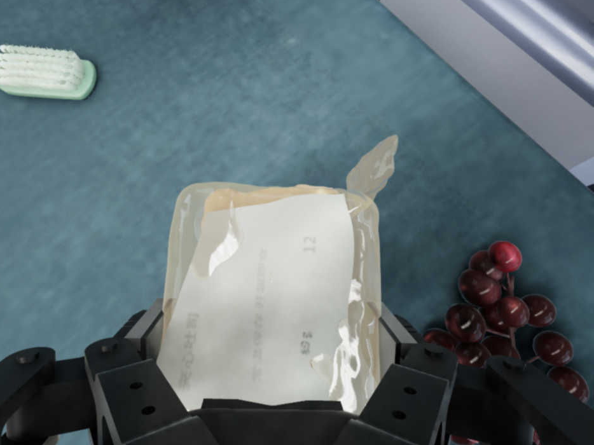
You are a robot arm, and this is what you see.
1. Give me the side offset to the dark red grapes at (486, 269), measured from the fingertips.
right by 13 cm
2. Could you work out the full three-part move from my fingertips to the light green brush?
left by 18 cm, up by 13 cm, forward by 14 cm
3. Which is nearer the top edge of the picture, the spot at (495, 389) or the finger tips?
the finger tips
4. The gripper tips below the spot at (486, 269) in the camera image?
yes
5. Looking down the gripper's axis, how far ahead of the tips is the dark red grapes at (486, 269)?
7 cm
